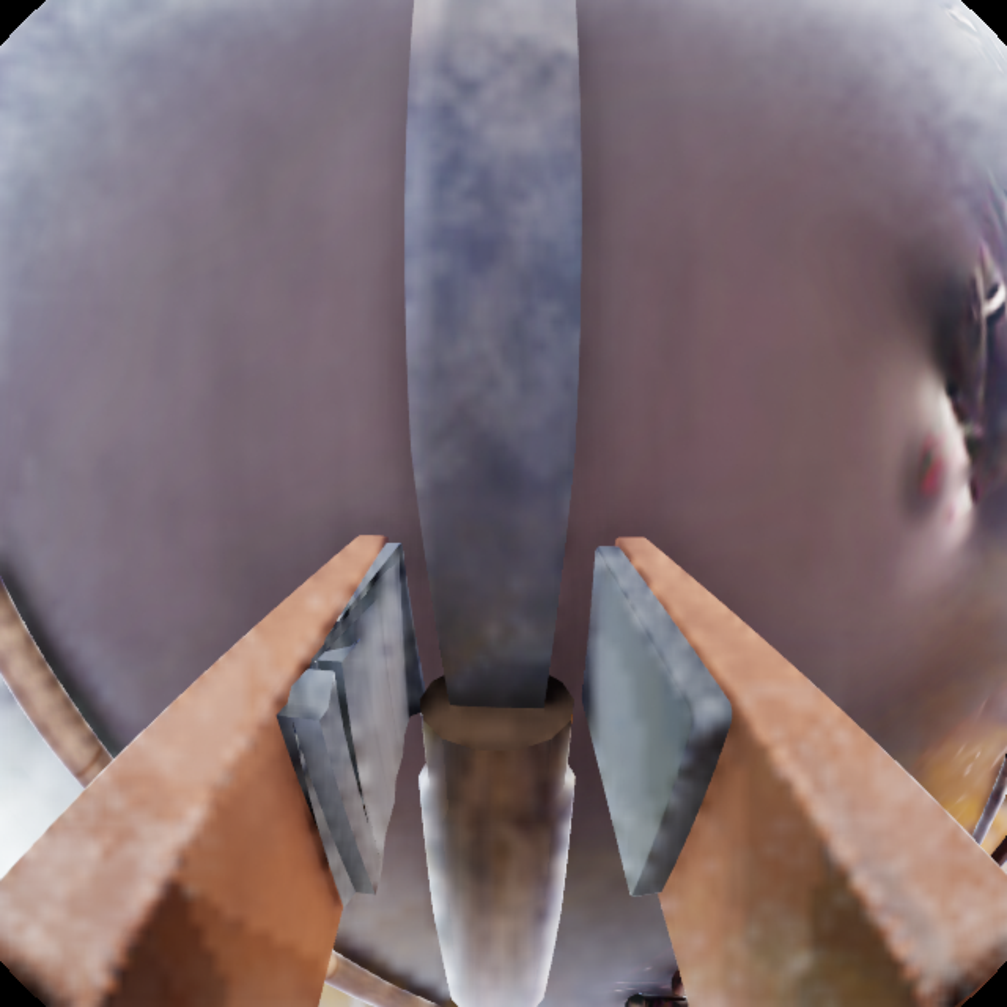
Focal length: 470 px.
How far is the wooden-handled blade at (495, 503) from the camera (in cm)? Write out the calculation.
Actual size ~ 1.8 cm
Opposite edges: (418, 503), (569, 503)
Apparent size = 569 - 418 = 151 px
Distance from the camera = focal length * actual size / apparent size = 470 * 1.8 / 151 = 5.6 cm
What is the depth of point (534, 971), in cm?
6.6
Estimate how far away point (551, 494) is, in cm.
5.5
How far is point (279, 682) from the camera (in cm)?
2.8
